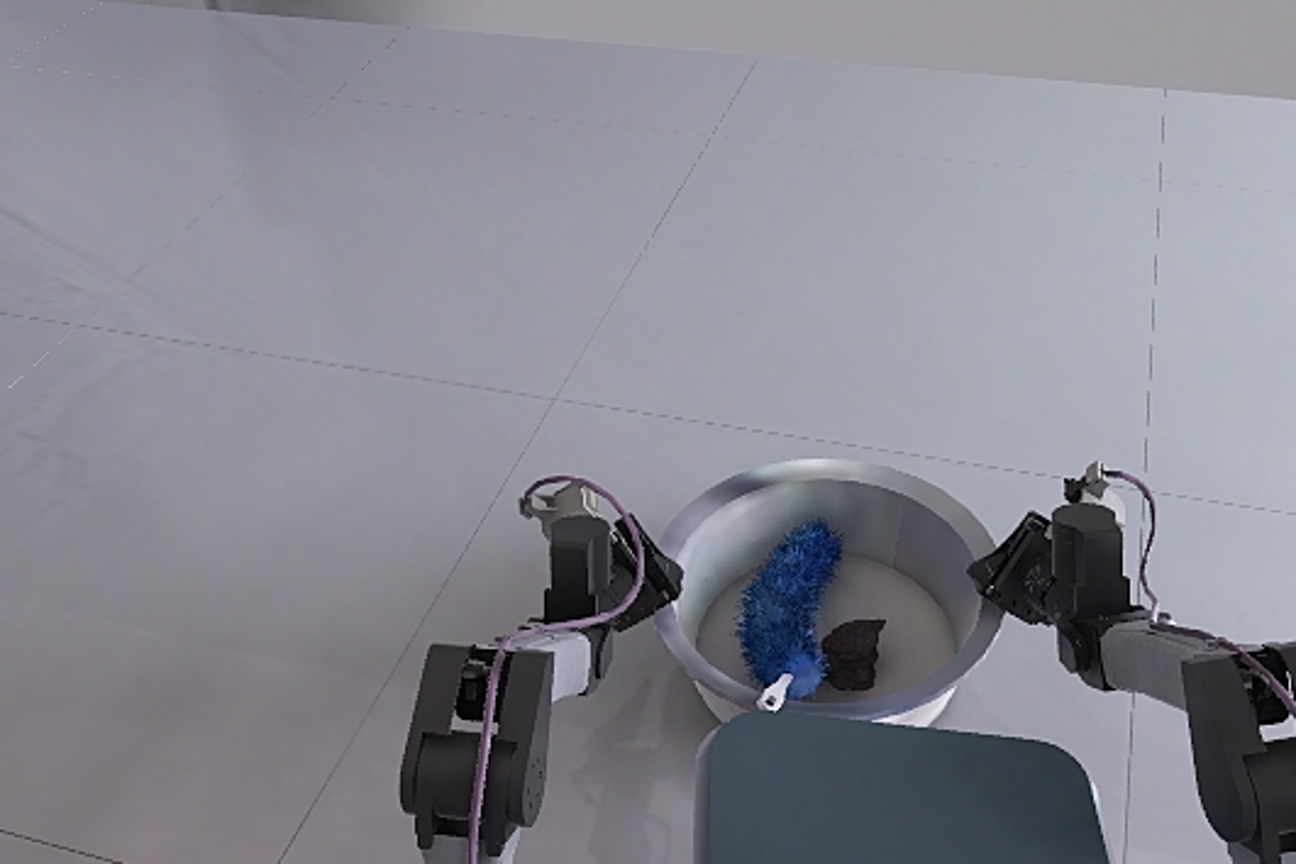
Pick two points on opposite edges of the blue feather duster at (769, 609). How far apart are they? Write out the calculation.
Actual span ≈ 9.4 cm
Edge pixels: (735, 605), (819, 617)
Apparent span = √((819 - 735)² + (617 - 605)²) = 85 px
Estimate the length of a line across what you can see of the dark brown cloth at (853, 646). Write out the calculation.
Actual span ≈ 7.6 cm
Edge pixels: (853, 619), (853, 690)
Apparent span = 690 - 619 = 71 px
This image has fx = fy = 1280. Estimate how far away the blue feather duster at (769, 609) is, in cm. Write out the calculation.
Distance from the camera = focal length × actual span / apparent span = 1280 × 9.4 / 85 = 141.6 cm
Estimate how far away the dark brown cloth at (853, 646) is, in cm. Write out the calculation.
Distance from the camera = focal length × actual span / apparent span = 1280 × 7.6 / 71 = 137.0 cm
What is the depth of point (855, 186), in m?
2.216
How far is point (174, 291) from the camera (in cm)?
206.3
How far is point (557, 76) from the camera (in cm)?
260.0
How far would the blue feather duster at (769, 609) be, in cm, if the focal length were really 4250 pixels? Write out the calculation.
Distance from the camera = focal length × actual span / apparent span = 4250 × 9.4 / 85 = 470.0 cm
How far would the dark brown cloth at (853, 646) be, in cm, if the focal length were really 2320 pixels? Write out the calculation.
Distance from the camera = focal length × actual span / apparent span = 2320 × 7.6 / 71 = 248.3 cm
